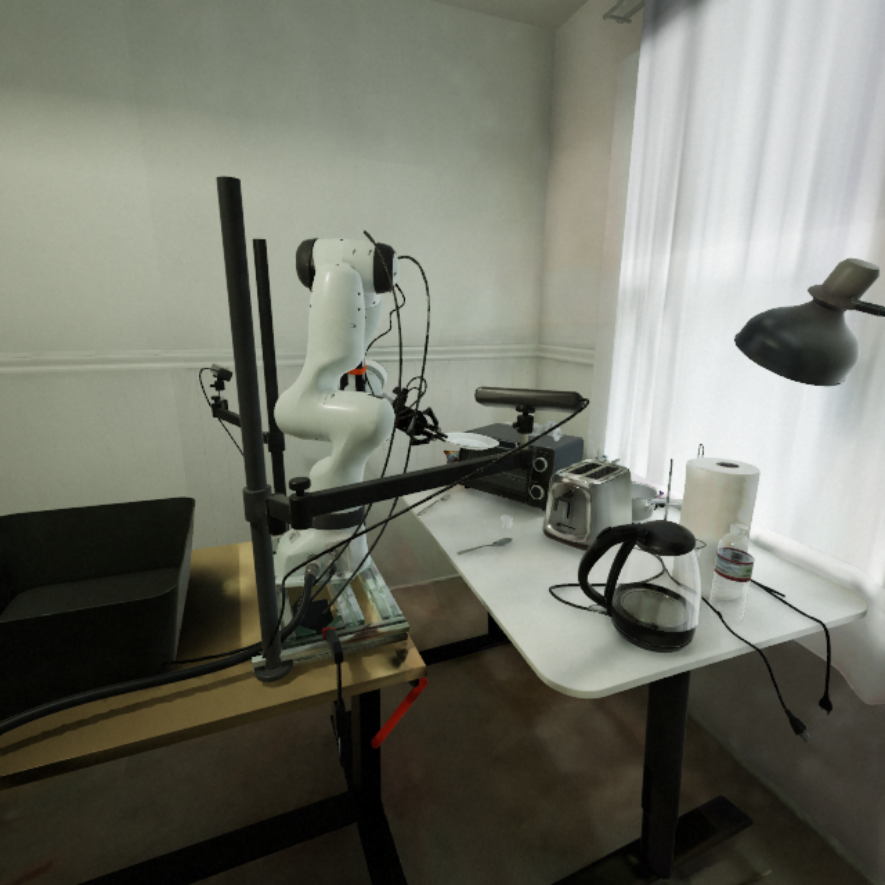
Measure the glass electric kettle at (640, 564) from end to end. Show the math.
Actual size ≈ 21.1 cm
Endpoints: (635, 640), (644, 522)
Apparent size = √((644 − 635)² + (640 − 522)²) = 118 px
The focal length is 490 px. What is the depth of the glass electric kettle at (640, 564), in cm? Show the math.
Depth = focal length × actual size ÷ apparent size = 490 × 21.1 ÷ 118 = 87.6 cm
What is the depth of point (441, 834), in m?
1.29
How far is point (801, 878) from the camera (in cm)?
119.0
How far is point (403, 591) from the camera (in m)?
2.44
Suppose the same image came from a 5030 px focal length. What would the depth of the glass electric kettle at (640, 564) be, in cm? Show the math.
Depth = focal length × actual size ÷ apparent size = 5030 × 21.1 ÷ 118 = 899.4 cm
